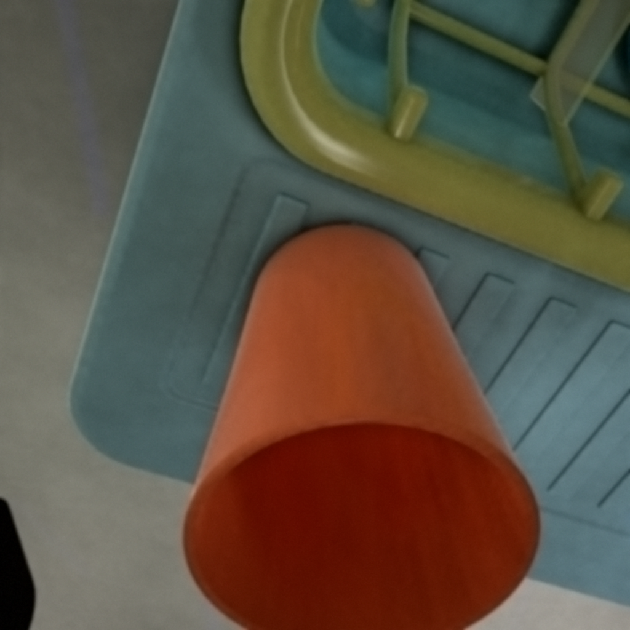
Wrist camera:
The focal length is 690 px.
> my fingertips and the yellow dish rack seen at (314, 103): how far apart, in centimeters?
5.5
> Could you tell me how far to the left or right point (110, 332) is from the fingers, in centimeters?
left 4.4
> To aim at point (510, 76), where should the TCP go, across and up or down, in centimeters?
right 3.8, up 3.7
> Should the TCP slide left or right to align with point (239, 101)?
left
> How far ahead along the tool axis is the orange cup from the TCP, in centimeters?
1.9
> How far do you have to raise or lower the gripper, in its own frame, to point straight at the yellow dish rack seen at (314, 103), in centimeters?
up 4.5
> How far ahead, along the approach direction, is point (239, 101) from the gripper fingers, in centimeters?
3.7
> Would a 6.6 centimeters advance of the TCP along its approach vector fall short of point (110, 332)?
no
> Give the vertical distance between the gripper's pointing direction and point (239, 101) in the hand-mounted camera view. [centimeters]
up 4.3
